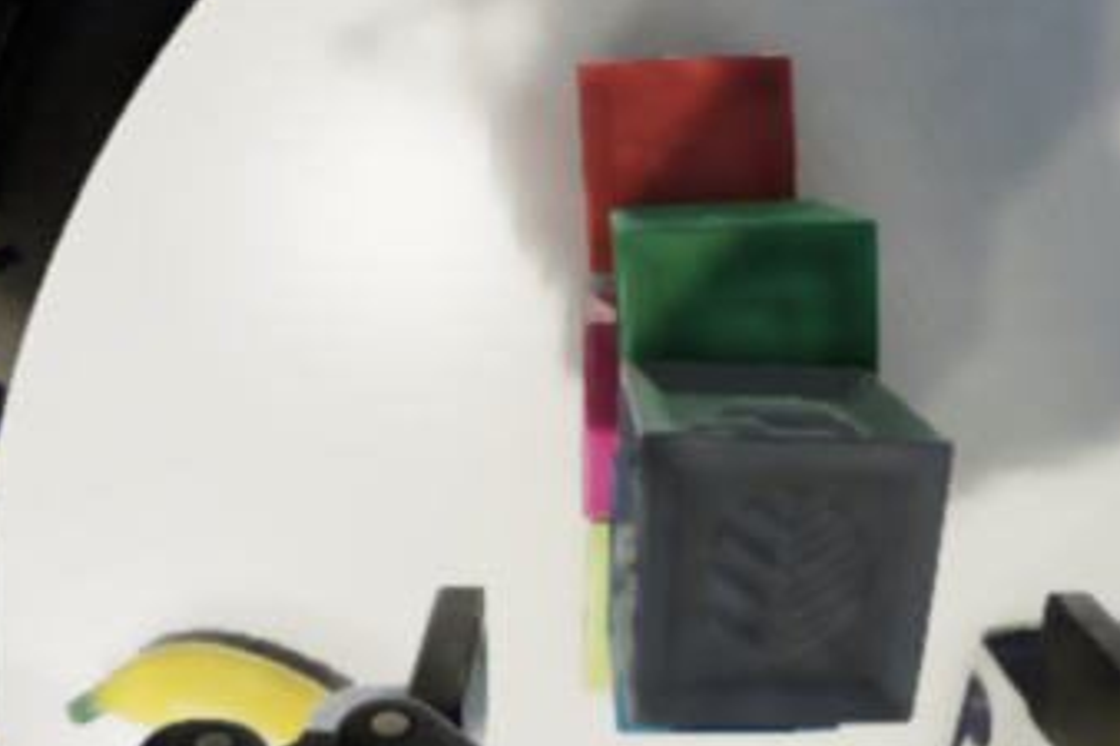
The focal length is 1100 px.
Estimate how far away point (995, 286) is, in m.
0.324
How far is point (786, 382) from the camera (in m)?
0.221
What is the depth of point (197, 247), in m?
0.329
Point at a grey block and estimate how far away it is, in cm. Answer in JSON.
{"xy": [737, 472], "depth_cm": 18.0}
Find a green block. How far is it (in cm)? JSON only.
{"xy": [697, 276], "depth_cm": 22.4}
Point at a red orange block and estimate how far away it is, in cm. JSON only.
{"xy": [644, 104], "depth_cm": 26.4}
